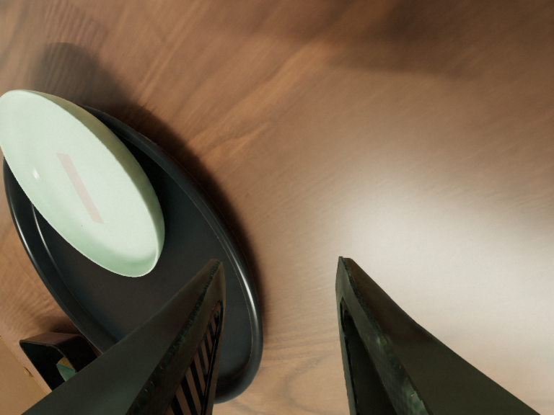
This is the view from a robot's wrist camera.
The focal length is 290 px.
- how far is the pale green plate @ x=115, y=194 from point x=518, y=266 in real life
- About 11.9 inches.
- How far is the pale green plate @ x=115, y=194 from me, looking through this camera?
- 10.5 inches from the camera.
- Quick sanity check: point x=531, y=246 more than 10 inches out from the camera? Reply YES or NO.
- NO
- Estimate how far point x=3, y=73 lies from point x=316, y=119 in the physical scene.
- Roughly 13.3 inches.
- Point x=316, y=119 is how far from the camera?
- Its depth is about 7.1 inches.
- How much farther from the camera is point x=3, y=73 than point x=518, y=266?
- I'd say 5.5 inches.
